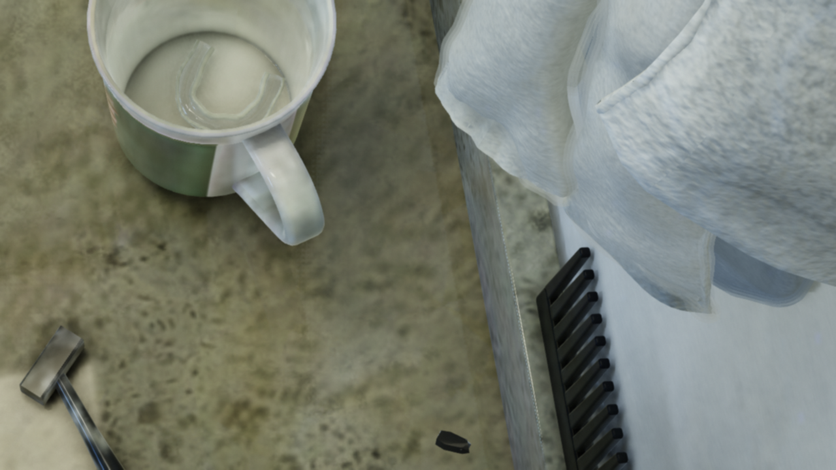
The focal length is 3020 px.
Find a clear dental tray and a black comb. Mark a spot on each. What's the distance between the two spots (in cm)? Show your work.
Clear dental tray: pixel (188, 87), depth ≈ 120.9 cm
Black comb: pixel (567, 414), depth ≈ 110.3 cm
Difference in the image plane ≈ 19.3 cm
Depth difference = 120.9 − 110.3 = 10.6 cm
Straight-line distance = √(difference in the image plane² + depth difference²) = √(19.3² + 10.6²) = 22.0 cm
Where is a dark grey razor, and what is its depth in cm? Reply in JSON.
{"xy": [54, 352], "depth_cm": 117.5}
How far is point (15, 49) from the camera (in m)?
1.22
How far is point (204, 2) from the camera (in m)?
1.20
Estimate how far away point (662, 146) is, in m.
0.64
